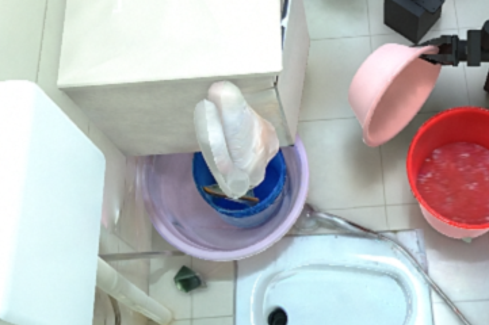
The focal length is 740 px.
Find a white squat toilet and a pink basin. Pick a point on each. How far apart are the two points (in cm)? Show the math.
White squat toilet: at (384, 305), depth ≈ 227.4 cm
Pink basin: at (374, 92), depth ≈ 184.5 cm
Gap in the image plane ≈ 66.2 cm
Depth gap = 227.4 - 184.5 = 42.9 cm
Total distance = sqrt(gap in the image plane^2 + depth gap^2) = sqrt(66.2^2 + 42.9^2) = 78.9 cm
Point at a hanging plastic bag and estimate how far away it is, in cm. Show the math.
Position in the image: (243, 138)
Edges: (205, 161), (257, 115)
Apparent size = sqrt((257 - 205)^2 + (161 - 115)^2) = 69 px
Actual size ≈ 16.4 cm
Depth = focal length * actual size / apparent size = 740 * 16.4 / 69 = 175.9 cm
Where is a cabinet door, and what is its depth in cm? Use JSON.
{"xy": [293, 79], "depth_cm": 194.4}
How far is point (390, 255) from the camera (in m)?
2.226
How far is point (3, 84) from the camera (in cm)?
117.1
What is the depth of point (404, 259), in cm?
221.7
